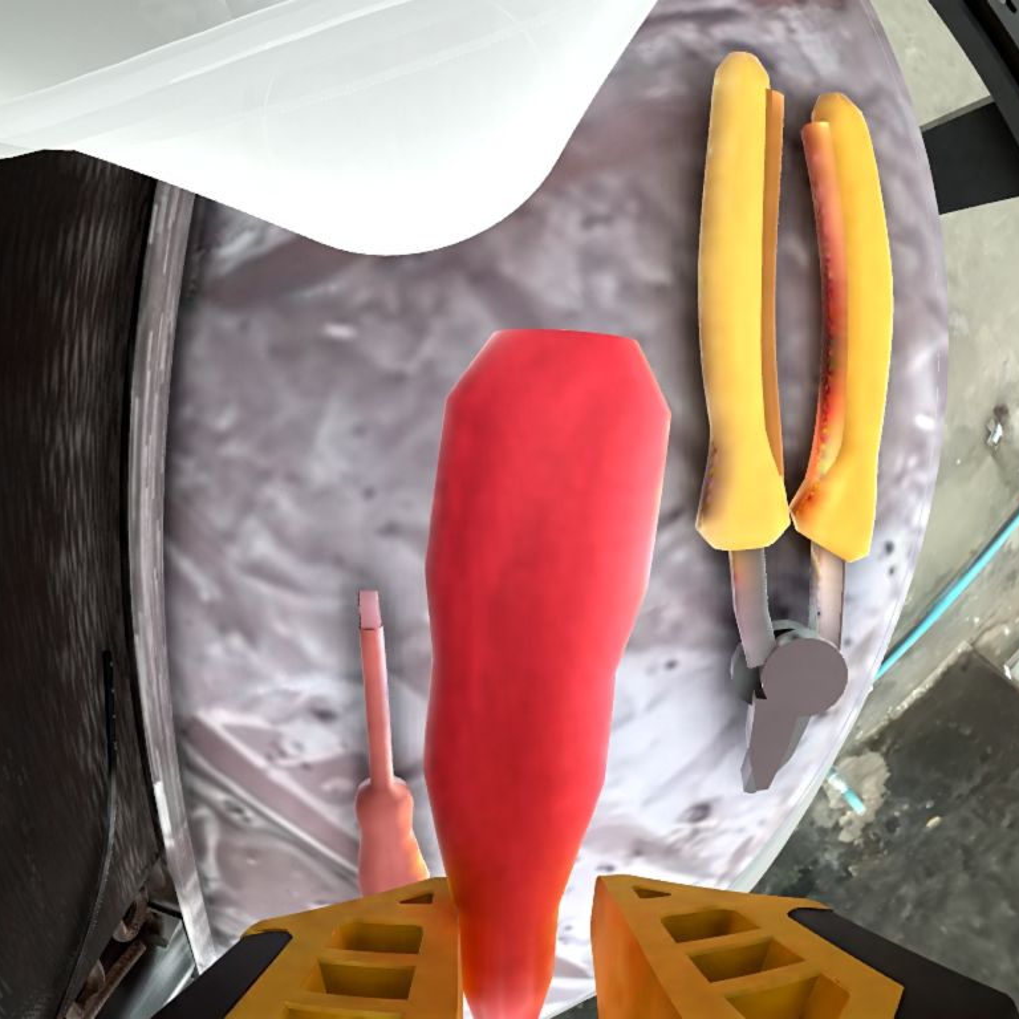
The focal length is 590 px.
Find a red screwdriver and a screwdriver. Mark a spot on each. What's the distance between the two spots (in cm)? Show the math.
Red screwdriver: at (494, 571), depth ≈ 5.0 cm
Screwdriver: at (384, 819), depth ≈ 16.3 cm
Offset across the image ≈ 9.5 cm
Depth offset = 16.3 - 5.0 = 11.3 cm
Straight-line distance = √(offset across the image² + depth offset²) = √(9.5² + 11.3²) = 14.8 cm
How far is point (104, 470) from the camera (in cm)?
13.9
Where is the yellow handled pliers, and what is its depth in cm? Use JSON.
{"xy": [748, 463], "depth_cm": 13.5}
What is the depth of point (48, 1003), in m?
0.10
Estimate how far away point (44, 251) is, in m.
0.10
